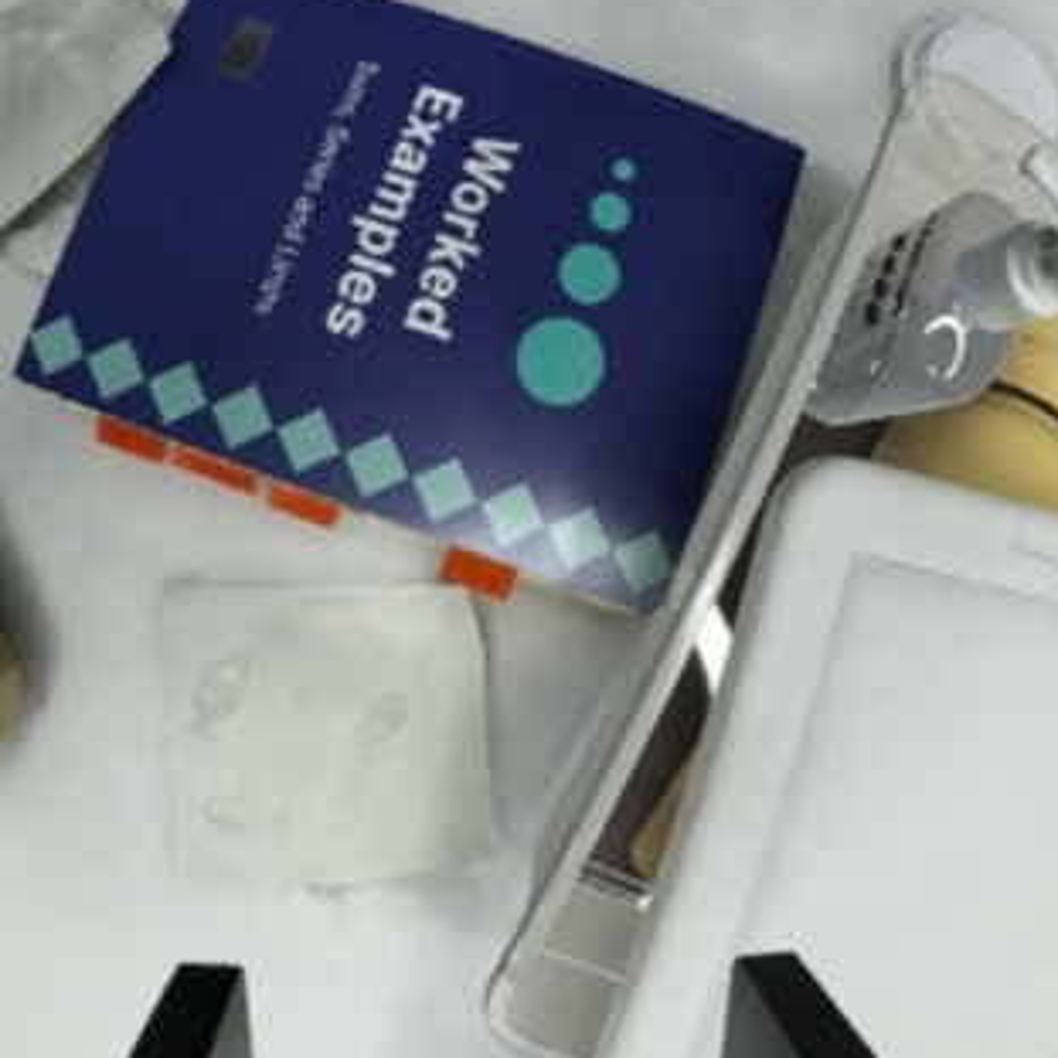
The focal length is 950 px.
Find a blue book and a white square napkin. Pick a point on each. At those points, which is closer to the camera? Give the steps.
Blue book: at (304, 226), depth ~ 32.1 cm
White square napkin: at (273, 770), depth ~ 35.6 cm
Depths: 32.1 < 35.6
Answer: blue book
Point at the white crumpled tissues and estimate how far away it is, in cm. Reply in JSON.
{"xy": [18, 8], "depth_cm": 35.3}
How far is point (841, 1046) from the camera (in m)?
0.07
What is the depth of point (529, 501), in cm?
31.7
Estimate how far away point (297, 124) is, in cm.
32.3
